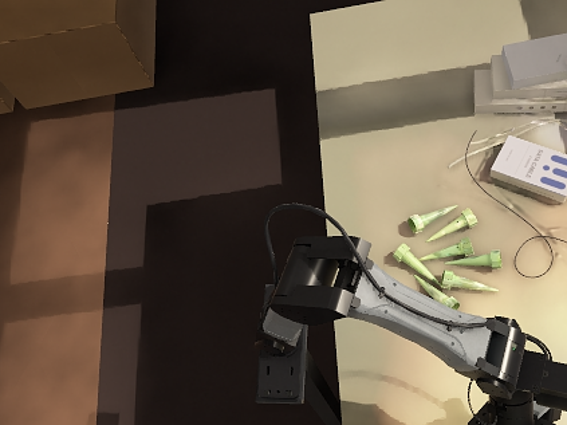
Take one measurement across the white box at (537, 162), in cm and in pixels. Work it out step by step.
Real size ≈ 8.9 cm
Edges: (527, 190), (543, 146)
Apparent size = √((543 - 527)² + (190 - 146)²) = 47 px
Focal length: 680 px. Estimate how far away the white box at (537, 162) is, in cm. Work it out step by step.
Distance from the camera = focal length × real size / apparent size = 680 × 8.9 / 47 = 128.8 cm
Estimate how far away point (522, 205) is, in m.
1.24
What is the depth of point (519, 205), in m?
1.24
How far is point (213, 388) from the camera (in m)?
1.94
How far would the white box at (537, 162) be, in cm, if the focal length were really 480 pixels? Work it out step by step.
Distance from the camera = focal length × real size / apparent size = 480 × 8.9 / 47 = 90.9 cm
